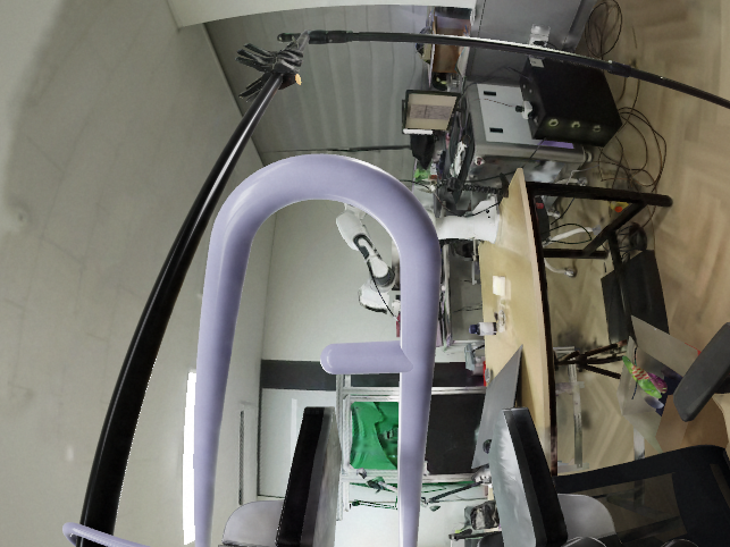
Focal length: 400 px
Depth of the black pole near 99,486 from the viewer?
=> approx. 176 mm
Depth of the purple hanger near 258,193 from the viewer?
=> approx. 56 mm
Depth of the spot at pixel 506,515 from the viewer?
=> approx. 76 mm
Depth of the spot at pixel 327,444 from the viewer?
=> approx. 81 mm
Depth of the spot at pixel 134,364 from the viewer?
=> approx. 235 mm
